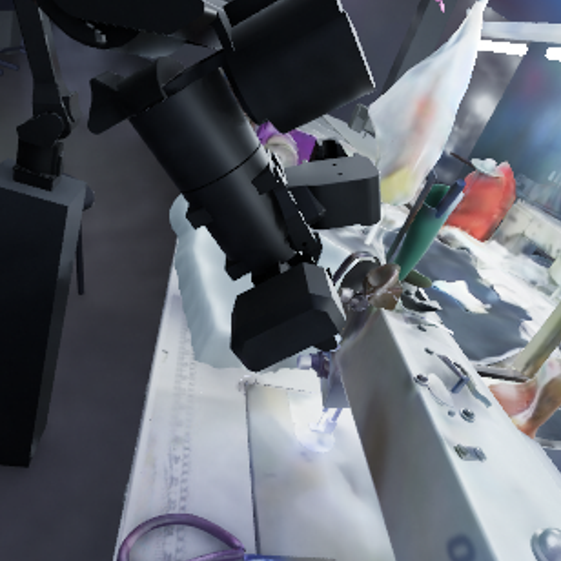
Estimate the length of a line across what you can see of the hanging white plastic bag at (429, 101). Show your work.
True size ≈ 15.6 cm
Opposite edges: (391, 86), (457, 112)
Size in pixels = √((457 − 391)² + (112 − 86)²) = 71 px
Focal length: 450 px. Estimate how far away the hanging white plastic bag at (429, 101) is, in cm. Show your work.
Depth = focal length × true size / size in pixels = 450 × 15.6 / 71 = 98.9 cm
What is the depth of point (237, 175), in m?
0.25
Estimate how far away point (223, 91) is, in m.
0.24
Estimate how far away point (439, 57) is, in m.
0.94
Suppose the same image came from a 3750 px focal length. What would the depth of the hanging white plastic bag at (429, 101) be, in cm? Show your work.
Depth = focal length × true size / size in pixels = 3750 × 15.6 / 71 = 823.9 cm
